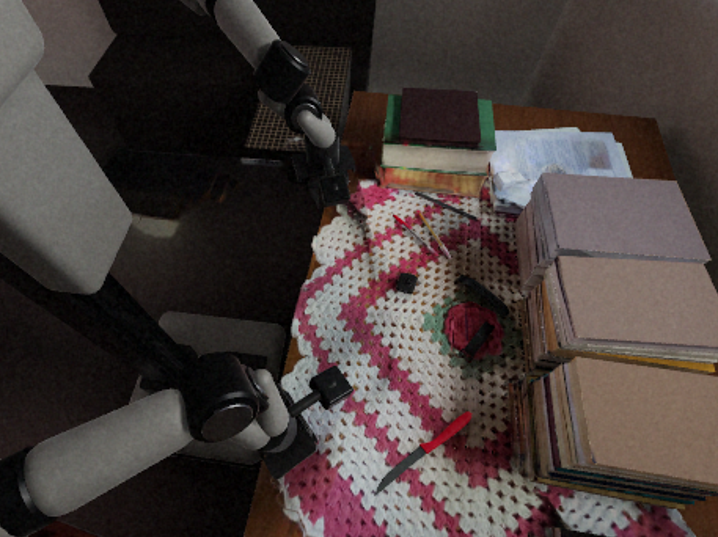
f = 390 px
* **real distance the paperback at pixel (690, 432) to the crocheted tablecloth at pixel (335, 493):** 47.3 centimeters
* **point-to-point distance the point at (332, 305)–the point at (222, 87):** 141.0 centimeters
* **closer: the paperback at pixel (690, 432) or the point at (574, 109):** the paperback at pixel (690, 432)
